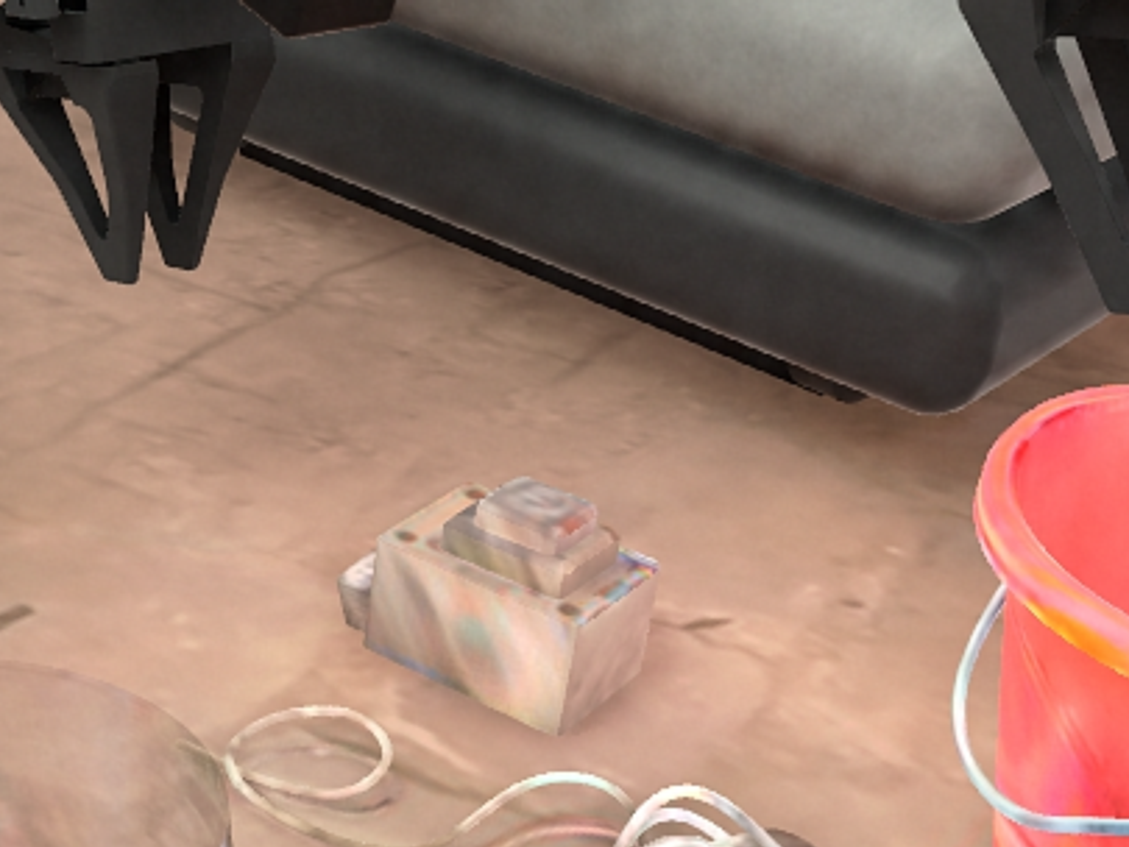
<question>need width of the small transformer near (436, 578)</question>
<answer>Close to 3.6in.</answer>
